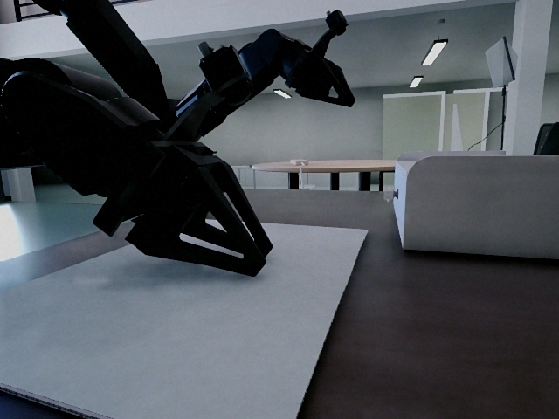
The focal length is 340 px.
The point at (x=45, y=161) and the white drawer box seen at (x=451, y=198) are thirty centimetres apart.
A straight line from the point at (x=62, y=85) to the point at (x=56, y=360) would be sixteen centimetres long.
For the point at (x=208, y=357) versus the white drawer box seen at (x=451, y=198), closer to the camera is the point at (x=208, y=357).
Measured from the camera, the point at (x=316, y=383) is thirteen centimetres away.
